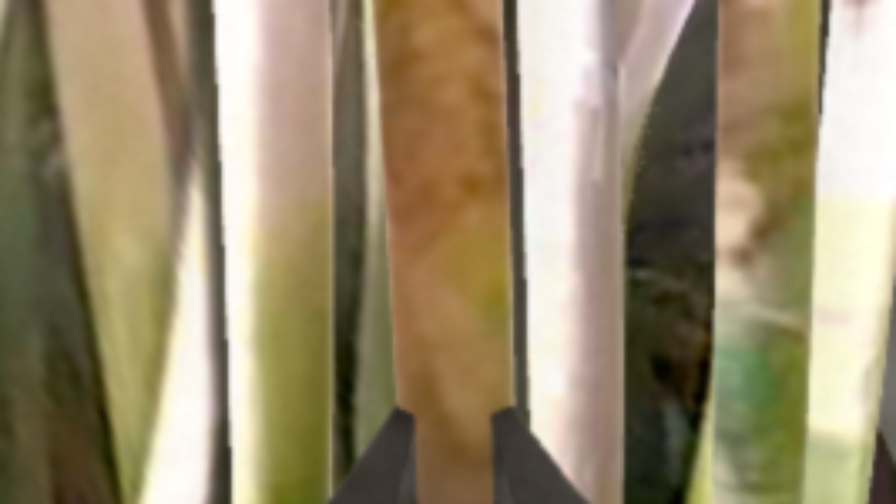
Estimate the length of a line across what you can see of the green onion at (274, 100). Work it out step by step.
Real size ≈ 1.8 cm
Edge pixels: (218, 103), (331, 98)
Size in pixels = sqrt((331 - 218)^2 + (103 - 98)^2) = 113 px
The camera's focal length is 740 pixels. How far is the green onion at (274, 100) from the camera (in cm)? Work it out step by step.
Distance from the camera = focal length * real size / size in pixels = 740 * 1.8 / 113 = 11.8 cm
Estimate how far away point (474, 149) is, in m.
0.101
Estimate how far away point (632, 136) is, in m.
0.163
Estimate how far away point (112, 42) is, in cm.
15.4
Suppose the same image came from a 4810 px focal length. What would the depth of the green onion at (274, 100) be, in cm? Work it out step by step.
Distance from the camera = focal length * real size / size in pixels = 4810 * 1.8 / 113 = 76.6 cm
